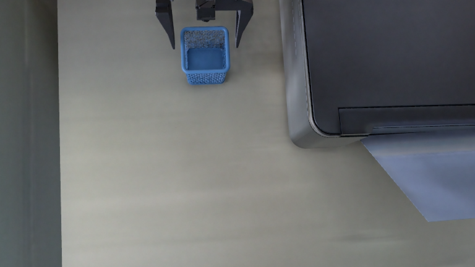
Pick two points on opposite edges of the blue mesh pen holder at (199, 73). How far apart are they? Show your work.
Real size ≈ 7.8 cm
Edges: (181, 56), (230, 54)
Size in pixels = √((230 − 181)² + (56 − 54)²) = 49 px
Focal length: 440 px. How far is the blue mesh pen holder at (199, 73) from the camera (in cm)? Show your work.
Depth = focal length × real size ÷ size in pixels = 440 × 7.8 ÷ 49 = 70.0 cm
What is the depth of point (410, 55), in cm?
65.0
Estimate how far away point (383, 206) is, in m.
0.796
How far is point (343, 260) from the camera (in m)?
0.778
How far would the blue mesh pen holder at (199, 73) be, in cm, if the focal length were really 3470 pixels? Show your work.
Depth = focal length × real size ÷ size in pixels = 3470 × 7.8 ÷ 49 = 552.4 cm
